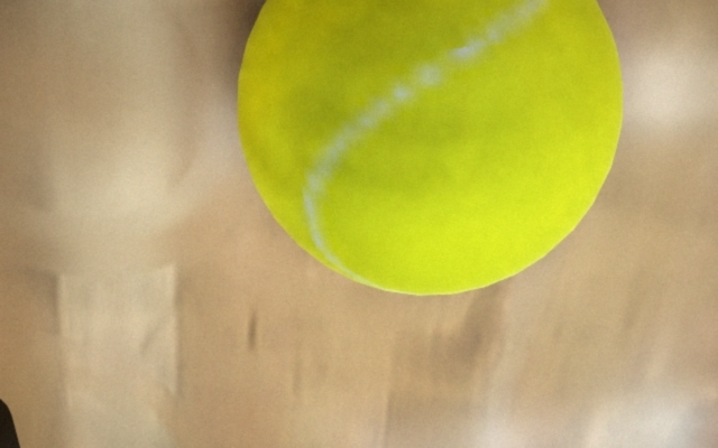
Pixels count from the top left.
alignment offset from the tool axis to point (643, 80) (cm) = right: 5 and up: 1
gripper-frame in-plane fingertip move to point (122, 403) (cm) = left: 7 and down: 8
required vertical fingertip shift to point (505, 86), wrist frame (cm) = up: 2
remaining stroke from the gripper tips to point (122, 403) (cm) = 9
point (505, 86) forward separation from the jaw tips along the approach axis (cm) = 4
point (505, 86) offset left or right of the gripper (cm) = right: 1
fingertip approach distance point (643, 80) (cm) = 10
